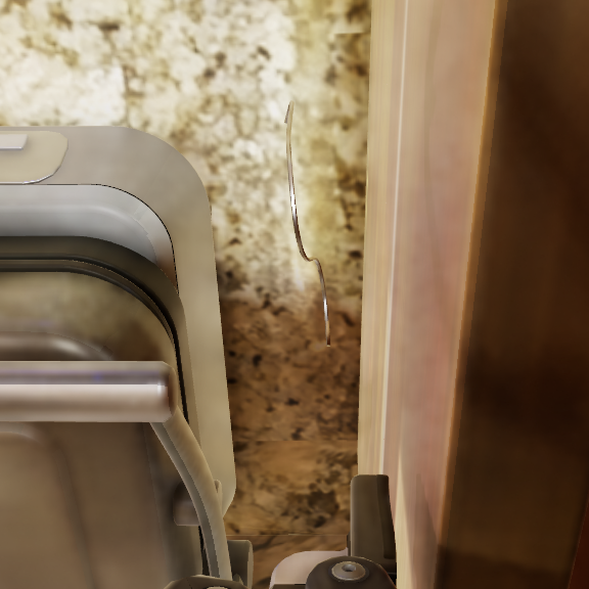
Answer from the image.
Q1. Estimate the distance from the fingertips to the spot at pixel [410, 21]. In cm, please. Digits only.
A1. 11.2

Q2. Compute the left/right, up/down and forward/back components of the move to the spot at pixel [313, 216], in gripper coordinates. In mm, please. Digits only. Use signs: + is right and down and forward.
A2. [-47, -29, 309]

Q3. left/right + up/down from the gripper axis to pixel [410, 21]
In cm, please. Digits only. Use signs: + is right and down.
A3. [-1.4, -9.9]

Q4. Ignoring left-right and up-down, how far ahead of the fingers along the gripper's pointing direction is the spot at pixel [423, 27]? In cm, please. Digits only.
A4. 2.0

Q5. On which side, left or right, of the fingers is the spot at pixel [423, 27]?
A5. left

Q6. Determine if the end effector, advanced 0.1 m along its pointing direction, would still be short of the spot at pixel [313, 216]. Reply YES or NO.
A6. YES

